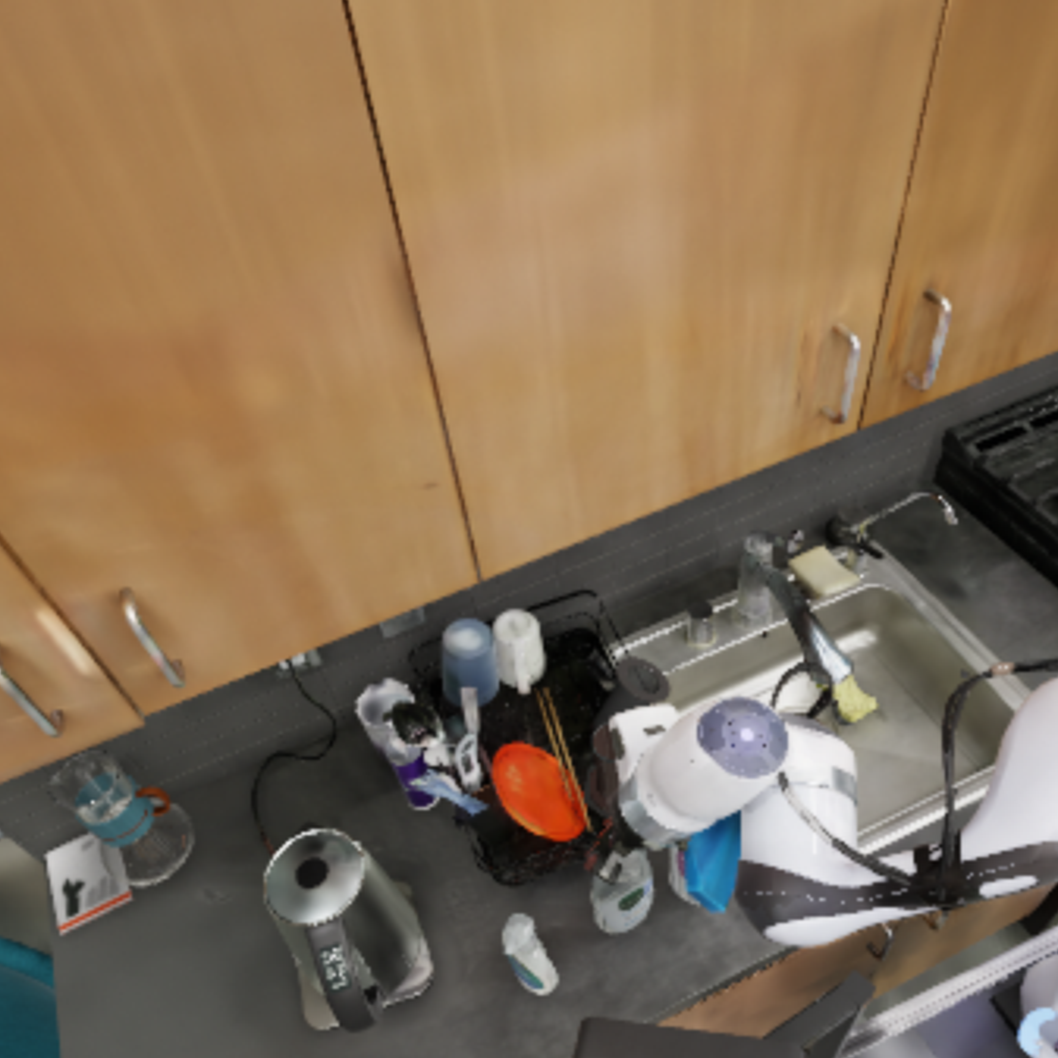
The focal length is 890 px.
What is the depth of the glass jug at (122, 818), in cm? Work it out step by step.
True size ≈ 21.3 cm
Opposite edges: (67, 763), (175, 870)
Size in the image = √((175 - 67)² + (870 - 763)²) = 152 px
Depth = focal length · true size / size in the image = 890 · 21.3 / 152 = 124.7 cm
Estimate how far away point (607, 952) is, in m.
1.162
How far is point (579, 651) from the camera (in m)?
1.458
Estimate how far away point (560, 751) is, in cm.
134.3
